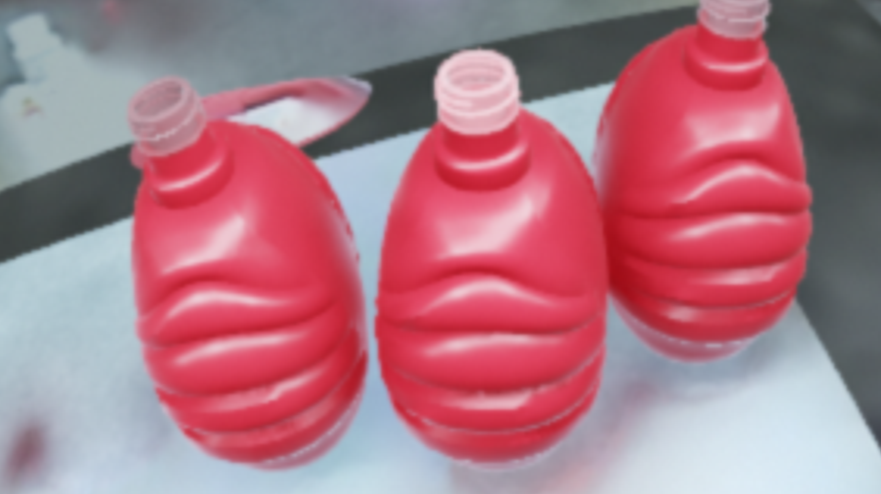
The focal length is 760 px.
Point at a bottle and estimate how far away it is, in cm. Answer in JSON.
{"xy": [513, 220], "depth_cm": 22.3}
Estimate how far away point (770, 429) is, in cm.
31.6
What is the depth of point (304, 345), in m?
0.243
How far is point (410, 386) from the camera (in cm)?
24.7
